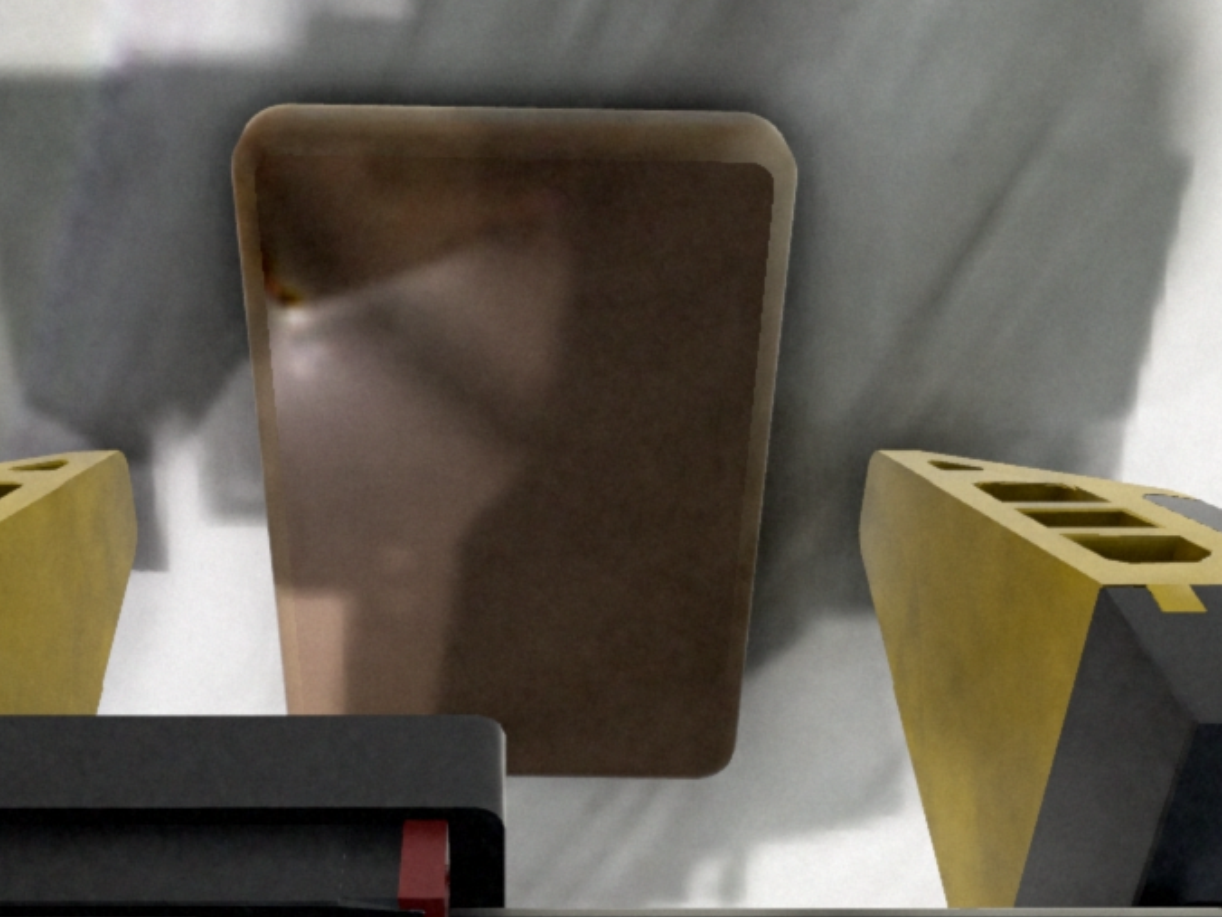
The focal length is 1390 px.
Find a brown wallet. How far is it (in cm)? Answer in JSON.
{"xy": [519, 293], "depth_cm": 15.8}
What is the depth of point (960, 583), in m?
0.145
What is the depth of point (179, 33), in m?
0.156
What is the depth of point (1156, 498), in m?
0.145
